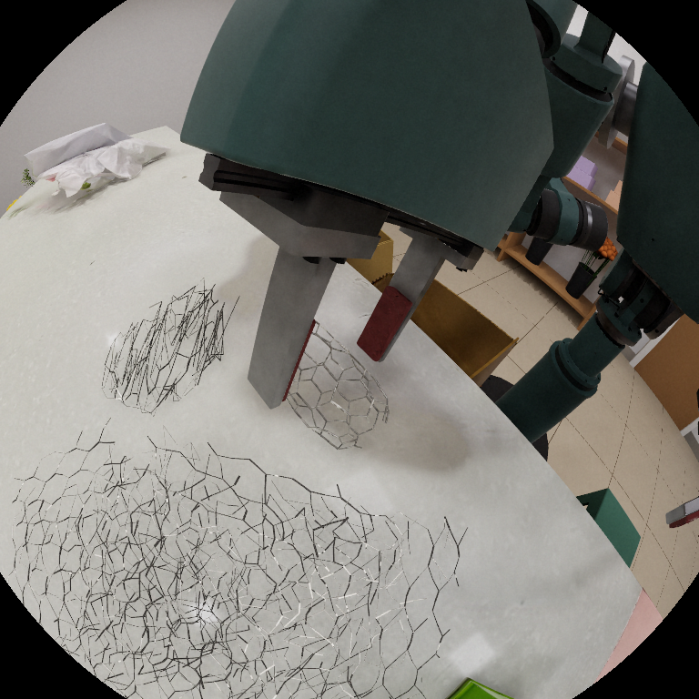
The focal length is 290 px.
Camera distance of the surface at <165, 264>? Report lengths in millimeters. I'd estimate 221 millimetres.
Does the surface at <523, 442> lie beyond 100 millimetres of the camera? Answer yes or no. Yes.
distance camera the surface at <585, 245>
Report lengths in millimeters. Somewhere near 234 millimetres.
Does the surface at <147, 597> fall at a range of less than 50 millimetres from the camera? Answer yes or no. No.
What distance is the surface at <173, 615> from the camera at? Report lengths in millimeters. Around 71 millimetres.
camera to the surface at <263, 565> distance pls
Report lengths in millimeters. I'd estimate 99 millimetres.
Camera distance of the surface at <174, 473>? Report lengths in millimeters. I'd say 118 millimetres.
